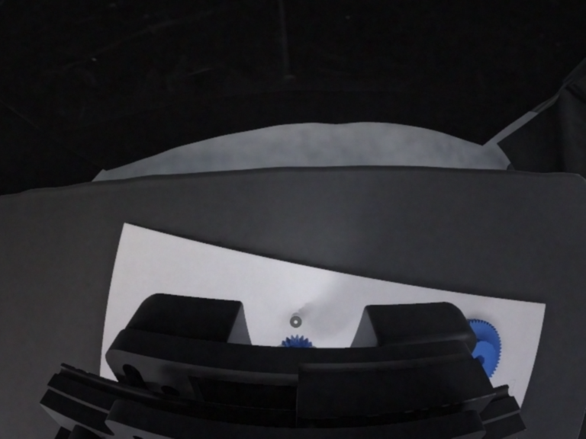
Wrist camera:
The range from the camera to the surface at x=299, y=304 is 7.8 in.
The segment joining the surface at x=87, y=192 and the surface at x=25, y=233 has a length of 4.1 in.
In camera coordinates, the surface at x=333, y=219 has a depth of 8.4 in.
